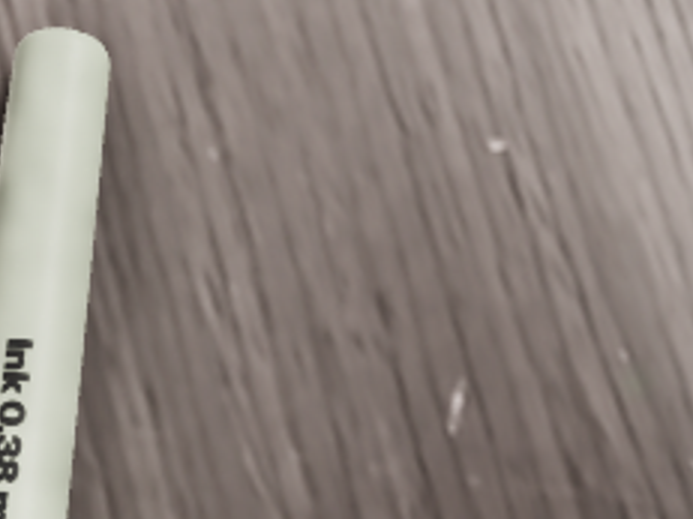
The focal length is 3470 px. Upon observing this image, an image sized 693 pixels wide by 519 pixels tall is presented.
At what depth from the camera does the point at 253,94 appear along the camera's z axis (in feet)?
1.204

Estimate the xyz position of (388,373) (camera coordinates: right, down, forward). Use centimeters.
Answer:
(0.4, 1.2, 35.7)

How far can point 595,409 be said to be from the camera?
0.359 meters

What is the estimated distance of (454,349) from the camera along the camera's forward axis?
14.13 inches

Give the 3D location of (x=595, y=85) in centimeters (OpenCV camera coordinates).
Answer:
(2.7, -1.9, 37.4)

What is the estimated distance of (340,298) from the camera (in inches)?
14.14

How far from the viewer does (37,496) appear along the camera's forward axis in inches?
13.12

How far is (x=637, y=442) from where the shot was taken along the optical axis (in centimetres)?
35.8

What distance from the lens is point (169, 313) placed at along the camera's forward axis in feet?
1.166

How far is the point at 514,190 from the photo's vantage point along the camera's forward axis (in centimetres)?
36.7

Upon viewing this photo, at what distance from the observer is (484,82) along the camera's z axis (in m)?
0.372
